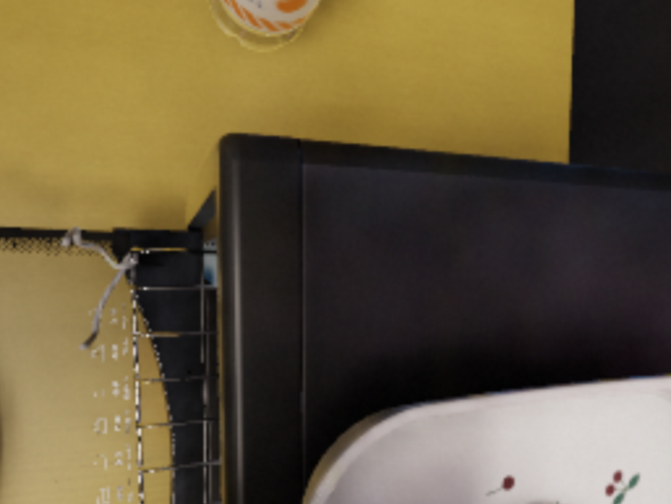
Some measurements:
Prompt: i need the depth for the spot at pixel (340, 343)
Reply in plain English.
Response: 135 millimetres from the camera.

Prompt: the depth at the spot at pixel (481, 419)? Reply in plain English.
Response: The depth is 130 millimetres.

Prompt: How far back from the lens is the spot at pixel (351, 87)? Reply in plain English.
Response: The camera is 354 millimetres from the spot at pixel (351, 87).

